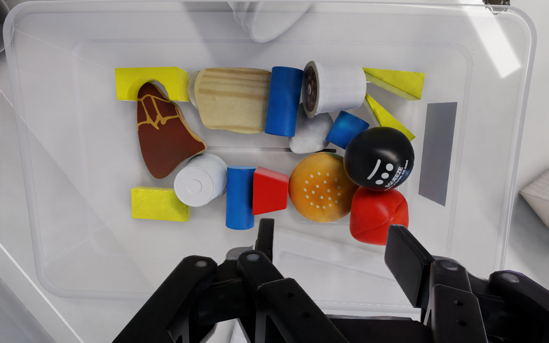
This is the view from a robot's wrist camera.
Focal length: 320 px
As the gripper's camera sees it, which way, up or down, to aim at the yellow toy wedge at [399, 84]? up
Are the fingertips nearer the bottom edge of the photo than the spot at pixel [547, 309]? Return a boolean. false
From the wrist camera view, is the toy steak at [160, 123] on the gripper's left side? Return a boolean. true
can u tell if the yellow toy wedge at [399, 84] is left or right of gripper right
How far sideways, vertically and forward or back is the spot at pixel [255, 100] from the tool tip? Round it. left by 2 in; up by 2 in; forward by 6 in
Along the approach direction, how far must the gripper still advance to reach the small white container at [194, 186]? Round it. around 5 in
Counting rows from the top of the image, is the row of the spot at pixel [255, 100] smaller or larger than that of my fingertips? smaller
